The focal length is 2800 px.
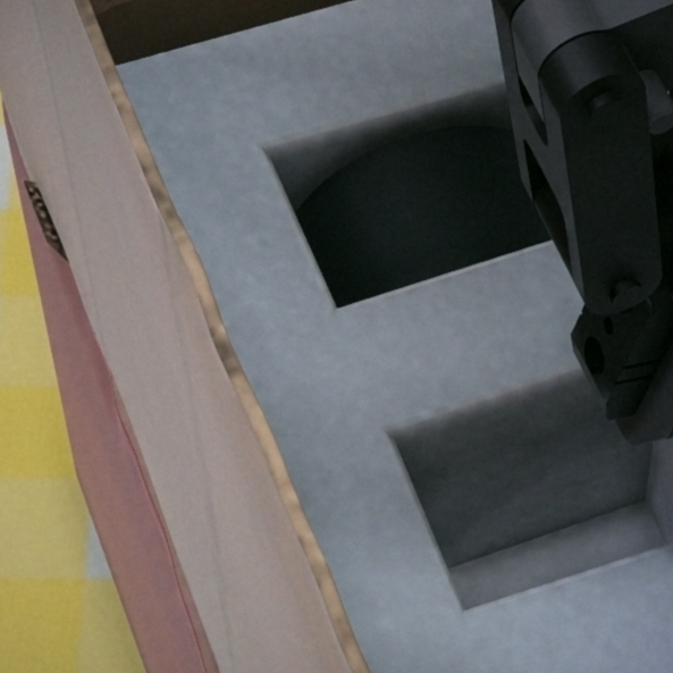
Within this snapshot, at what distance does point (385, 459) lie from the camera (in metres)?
0.499

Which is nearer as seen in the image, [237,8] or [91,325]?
[91,325]

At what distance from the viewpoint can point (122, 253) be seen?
0.398 metres

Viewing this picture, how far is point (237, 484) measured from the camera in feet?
1.114

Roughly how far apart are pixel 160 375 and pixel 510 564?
0.558 ft

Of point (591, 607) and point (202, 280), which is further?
point (591, 607)

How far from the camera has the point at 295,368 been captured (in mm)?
509

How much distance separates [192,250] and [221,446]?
33 mm

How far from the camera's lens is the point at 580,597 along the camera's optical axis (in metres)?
0.484

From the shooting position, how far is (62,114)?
0.425m

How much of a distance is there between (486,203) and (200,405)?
0.629 feet

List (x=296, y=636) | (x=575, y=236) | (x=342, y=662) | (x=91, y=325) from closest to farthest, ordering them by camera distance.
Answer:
(x=342, y=662), (x=296, y=636), (x=575, y=236), (x=91, y=325)

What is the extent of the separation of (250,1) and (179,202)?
5.7 centimetres

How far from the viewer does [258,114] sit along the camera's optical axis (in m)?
0.539

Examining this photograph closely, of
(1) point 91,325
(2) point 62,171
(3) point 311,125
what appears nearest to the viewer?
(2) point 62,171

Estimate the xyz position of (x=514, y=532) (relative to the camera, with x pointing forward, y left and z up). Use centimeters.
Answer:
(55.1, -3.5, -3.9)

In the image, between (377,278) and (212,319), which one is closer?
(212,319)

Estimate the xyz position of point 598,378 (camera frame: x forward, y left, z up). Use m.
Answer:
(0.442, -0.041, -0.007)

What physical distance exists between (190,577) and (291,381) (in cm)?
5.8

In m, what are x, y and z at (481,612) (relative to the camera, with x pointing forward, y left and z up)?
(0.482, -0.025, -0.047)

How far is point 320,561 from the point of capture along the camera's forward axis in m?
0.299

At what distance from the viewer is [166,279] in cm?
34.2
